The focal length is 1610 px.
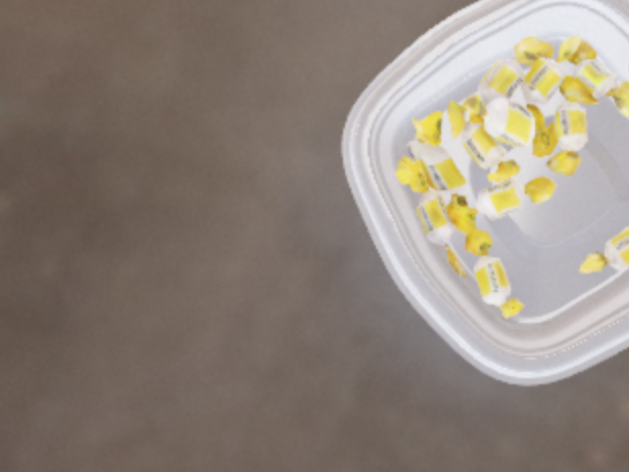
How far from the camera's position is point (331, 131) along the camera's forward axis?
823mm

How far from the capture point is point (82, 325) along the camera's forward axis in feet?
2.663

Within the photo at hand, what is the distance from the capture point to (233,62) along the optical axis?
0.830 m

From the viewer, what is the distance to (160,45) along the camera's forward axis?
2.729 ft

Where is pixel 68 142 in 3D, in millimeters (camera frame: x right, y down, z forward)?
(-123, -47, 826)

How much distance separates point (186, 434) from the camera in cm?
80.2

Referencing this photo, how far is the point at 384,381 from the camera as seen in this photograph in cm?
80.3

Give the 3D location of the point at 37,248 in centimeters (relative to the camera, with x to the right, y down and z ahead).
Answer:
(-13.6, 0.6, 81.8)

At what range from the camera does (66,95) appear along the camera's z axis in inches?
32.66

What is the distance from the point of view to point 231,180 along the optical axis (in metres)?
0.820

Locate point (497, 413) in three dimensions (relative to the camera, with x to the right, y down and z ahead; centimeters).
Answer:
(9.0, 8.8, 79.9)

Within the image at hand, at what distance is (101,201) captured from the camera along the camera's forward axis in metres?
0.821
